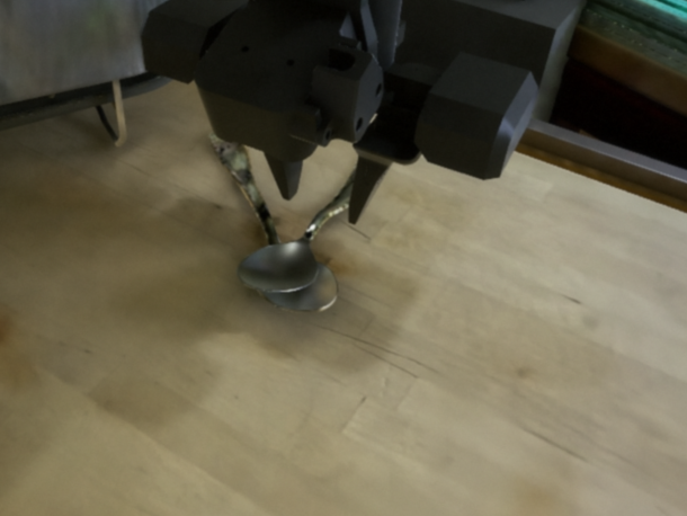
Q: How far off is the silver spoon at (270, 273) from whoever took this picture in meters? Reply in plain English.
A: In camera coordinates, the silver spoon at (270, 273) has a depth of 0.367 meters.
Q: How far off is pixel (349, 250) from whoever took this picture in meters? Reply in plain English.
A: In camera coordinates, pixel (349, 250) has a depth of 0.396 meters.
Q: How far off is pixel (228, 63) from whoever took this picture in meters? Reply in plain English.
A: In camera coordinates, pixel (228, 63) has a depth of 0.272 meters.
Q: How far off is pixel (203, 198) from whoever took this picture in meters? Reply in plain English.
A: In camera coordinates, pixel (203, 198) has a depth of 0.420 meters.
